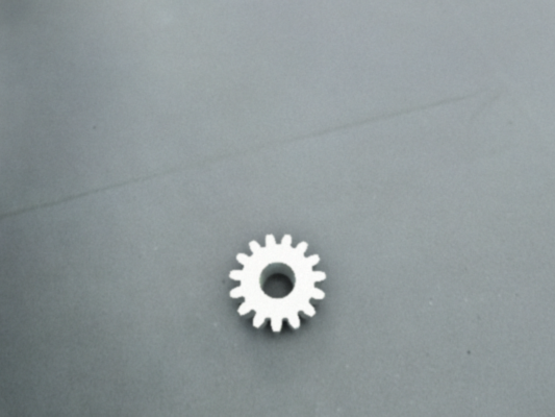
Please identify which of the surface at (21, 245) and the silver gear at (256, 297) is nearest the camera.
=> silver gear at (256, 297)
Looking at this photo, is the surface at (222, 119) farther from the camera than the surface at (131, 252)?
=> yes
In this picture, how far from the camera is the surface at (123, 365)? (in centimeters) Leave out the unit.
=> 15.0
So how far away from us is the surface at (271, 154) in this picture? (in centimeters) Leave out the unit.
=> 19.2
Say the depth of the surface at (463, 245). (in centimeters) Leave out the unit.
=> 16.9
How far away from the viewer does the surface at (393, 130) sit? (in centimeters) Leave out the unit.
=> 19.7
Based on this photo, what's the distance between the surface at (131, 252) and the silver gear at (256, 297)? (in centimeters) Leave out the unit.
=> 7.7
